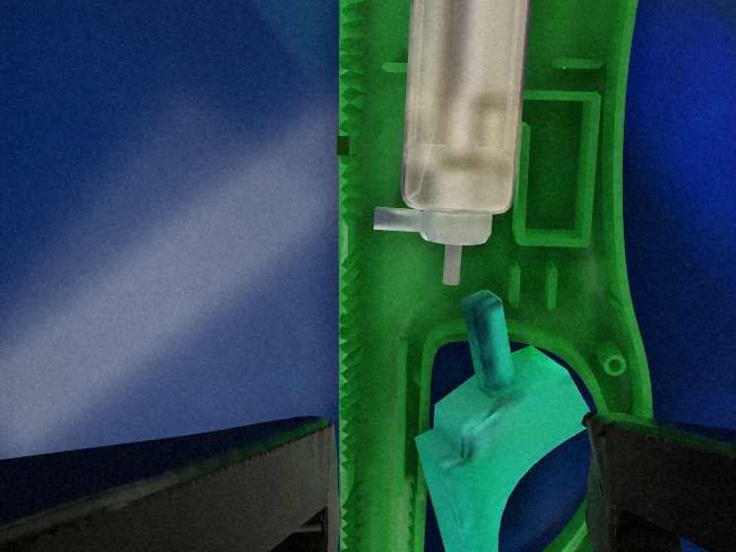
| tool-frame move to the translucent gas tank | left by 0.0 cm; up by 4.2 cm; forward by 0.9 cm |
| fingertips → the point at 342,423 | 2.0 cm |
| TCP lateral offset to the teal trigger | right by 0.2 cm |
| the teal trigger along-axis offset from the gripper tips | 0.5 cm |
| the point at 581,402 distance from fingertips | 2.0 cm |
